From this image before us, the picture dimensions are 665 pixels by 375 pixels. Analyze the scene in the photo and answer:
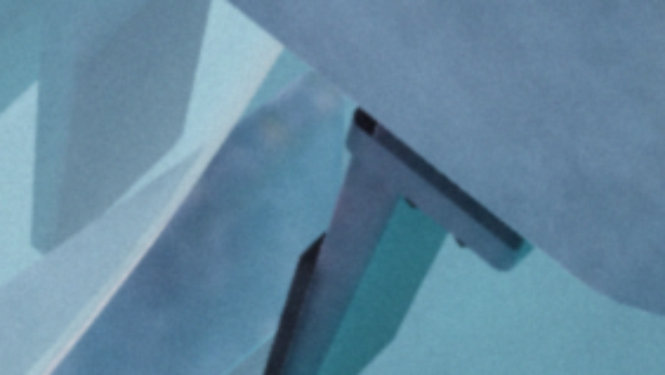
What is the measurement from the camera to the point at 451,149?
293 millimetres

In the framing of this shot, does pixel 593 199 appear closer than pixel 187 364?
Yes

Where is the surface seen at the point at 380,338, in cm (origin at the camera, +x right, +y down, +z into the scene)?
(0.8, 2.4, 39.3)

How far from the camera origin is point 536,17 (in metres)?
0.266

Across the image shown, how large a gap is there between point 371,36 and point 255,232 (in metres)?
0.121

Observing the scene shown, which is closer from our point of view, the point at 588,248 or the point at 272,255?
the point at 588,248

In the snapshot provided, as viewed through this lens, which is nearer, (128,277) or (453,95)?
(453,95)

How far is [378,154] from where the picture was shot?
311 millimetres

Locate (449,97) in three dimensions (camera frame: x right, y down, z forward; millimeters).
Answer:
(13, -10, 286)

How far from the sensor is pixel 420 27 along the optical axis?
0.281 metres

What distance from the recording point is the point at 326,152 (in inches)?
16.44

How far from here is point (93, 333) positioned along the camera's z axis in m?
0.374

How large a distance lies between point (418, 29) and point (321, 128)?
0.132 m

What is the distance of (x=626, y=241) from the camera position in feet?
0.923

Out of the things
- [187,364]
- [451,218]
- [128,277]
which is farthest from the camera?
[187,364]

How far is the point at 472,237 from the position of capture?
1.012ft

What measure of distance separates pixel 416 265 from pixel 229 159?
4.1cm

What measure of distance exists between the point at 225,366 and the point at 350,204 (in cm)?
8.9

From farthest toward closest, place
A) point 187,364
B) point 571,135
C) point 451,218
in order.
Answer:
point 187,364
point 451,218
point 571,135

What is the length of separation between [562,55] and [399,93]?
0.031m

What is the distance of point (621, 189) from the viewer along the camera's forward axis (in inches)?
10.83

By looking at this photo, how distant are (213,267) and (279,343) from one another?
3.2cm

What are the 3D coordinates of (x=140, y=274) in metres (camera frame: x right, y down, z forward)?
(-0.029, 0.013, 0.380)
